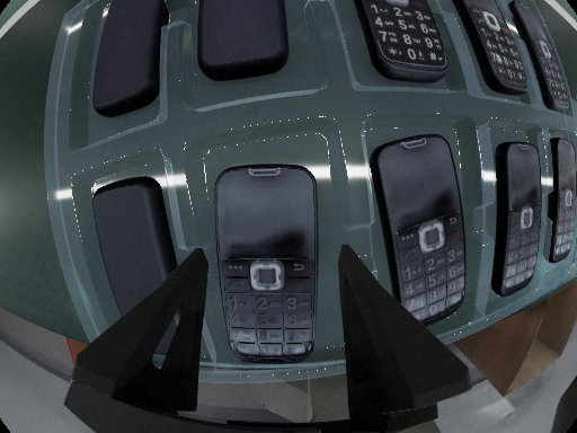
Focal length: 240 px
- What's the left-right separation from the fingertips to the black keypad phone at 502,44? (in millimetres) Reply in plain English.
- I need to move sideways to line up with the black keypad phone at 502,44, and the move is 174 mm right.
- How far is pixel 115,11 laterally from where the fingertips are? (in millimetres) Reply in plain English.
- The left/right gap between the gripper fingers and pixel 115,11 measures 117 mm left.
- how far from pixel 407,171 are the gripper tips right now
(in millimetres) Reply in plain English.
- Pixel 407,171 sits 83 mm from the gripper's fingertips.
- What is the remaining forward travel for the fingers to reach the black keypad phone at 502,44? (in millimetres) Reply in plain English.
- Measured along the approach axis, the fingertips are short of the black keypad phone at 502,44 by 94 mm.
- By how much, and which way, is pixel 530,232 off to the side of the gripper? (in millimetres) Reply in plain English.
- Taken left-right from the claw, pixel 530,232 is located 196 mm right.
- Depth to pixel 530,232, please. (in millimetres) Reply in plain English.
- The distance between the lens and pixel 530,232 is 121 mm.
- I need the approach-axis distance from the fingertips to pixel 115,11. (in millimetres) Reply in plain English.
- Moving straight along its axis, the tool tip reaches the level of pixel 115,11 after 102 mm.
